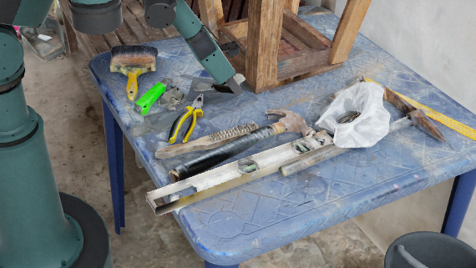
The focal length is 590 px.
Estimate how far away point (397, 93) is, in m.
1.479
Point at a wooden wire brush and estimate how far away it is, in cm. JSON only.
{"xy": [194, 144], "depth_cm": 129.7}
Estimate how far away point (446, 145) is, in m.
1.328
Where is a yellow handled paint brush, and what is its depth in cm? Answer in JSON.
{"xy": [141, 56], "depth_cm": 157.6}
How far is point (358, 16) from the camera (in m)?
1.471
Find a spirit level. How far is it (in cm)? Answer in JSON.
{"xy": [217, 183], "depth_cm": 120.1}
